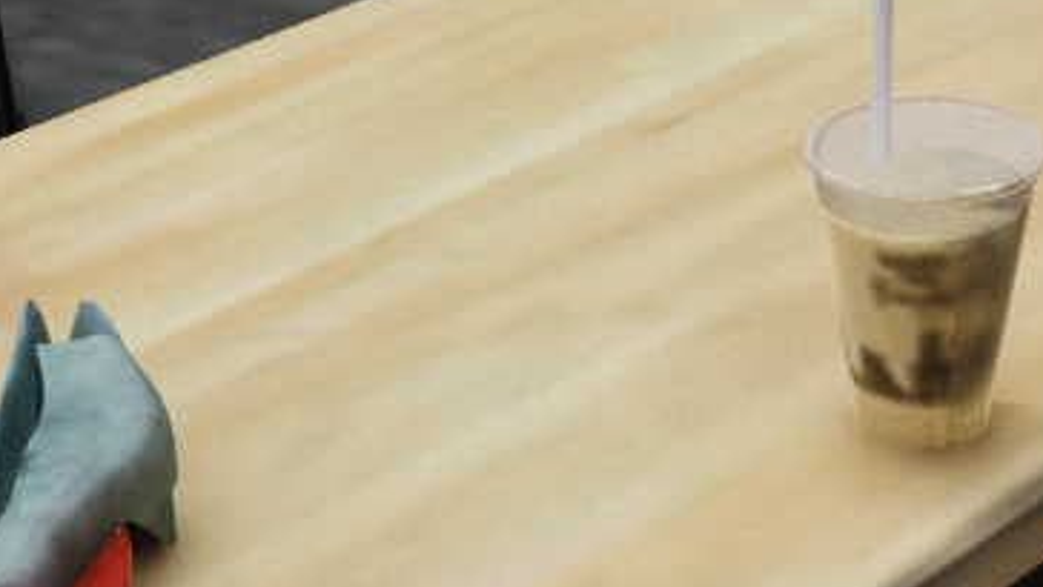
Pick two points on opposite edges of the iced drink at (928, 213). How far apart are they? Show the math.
Actual size ≈ 8.5 cm
Edge pixels: (817, 187), (1022, 235)
Apparent size = √((1022 - 817)² + (235 - 187)²) = 211 px
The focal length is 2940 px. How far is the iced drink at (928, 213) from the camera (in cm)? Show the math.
Distance from the camera = focal length · actual size / apparent size = 2940 · 8.5 / 211 = 118.4 cm
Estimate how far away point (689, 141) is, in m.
1.493
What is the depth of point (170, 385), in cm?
126.9
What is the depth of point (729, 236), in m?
1.399
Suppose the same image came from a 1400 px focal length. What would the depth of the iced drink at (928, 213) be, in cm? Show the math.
Distance from the camera = focal length · actual size / apparent size = 1400 · 8.5 / 211 = 56.4 cm
